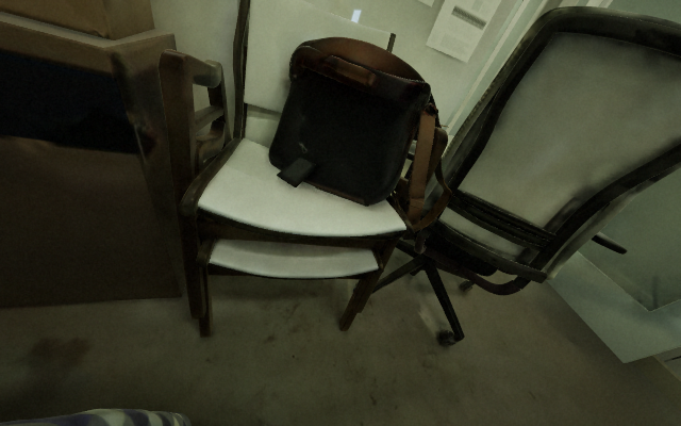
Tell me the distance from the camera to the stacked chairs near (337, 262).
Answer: 60.1 cm.
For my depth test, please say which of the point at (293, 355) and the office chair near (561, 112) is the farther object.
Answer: The point at (293, 355).
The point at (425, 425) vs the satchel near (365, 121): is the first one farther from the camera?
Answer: Yes.
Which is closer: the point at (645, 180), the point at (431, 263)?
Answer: The point at (645, 180).
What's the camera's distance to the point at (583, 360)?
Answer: 112.4 cm.
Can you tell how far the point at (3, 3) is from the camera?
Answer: 33.4 cm.
